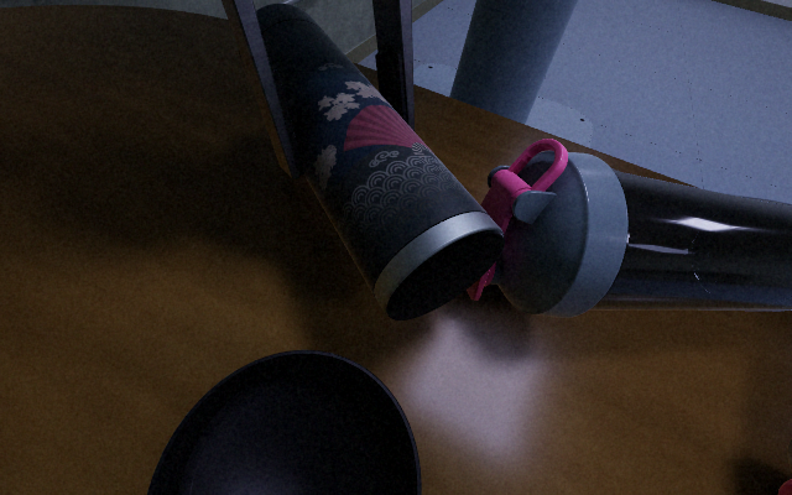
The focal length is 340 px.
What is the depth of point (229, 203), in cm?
24.5
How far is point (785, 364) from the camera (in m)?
0.22
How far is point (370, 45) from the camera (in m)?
1.65
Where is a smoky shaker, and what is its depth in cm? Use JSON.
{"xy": [722, 230], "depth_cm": 16.9}
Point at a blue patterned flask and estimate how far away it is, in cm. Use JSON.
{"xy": [427, 254], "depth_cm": 12.6}
